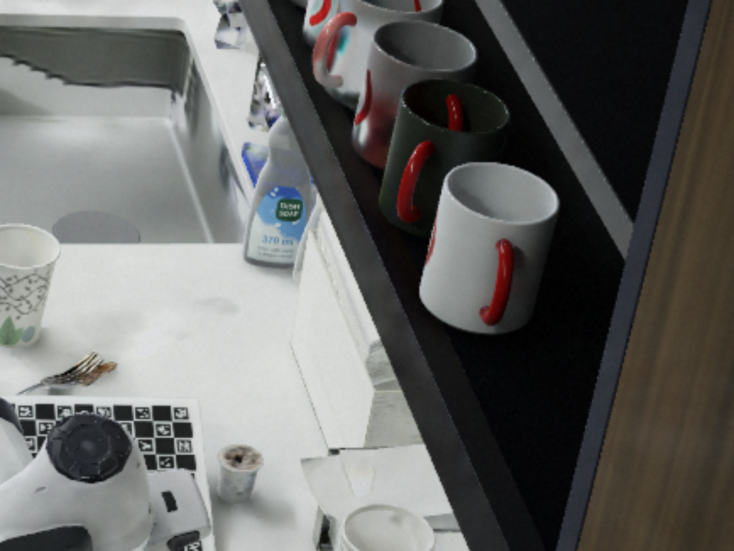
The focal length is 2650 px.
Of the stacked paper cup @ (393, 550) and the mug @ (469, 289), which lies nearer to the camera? The mug is closer.
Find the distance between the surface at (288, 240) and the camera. It's about 3.07 m away.
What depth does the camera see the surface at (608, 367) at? Roughly 1.49 m from the viewpoint.
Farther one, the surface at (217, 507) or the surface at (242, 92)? I'd go with the surface at (242, 92).
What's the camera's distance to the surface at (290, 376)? 2.92 m, roughly.
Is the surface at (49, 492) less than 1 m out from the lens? no
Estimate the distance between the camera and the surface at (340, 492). It's about 2.56 m away.
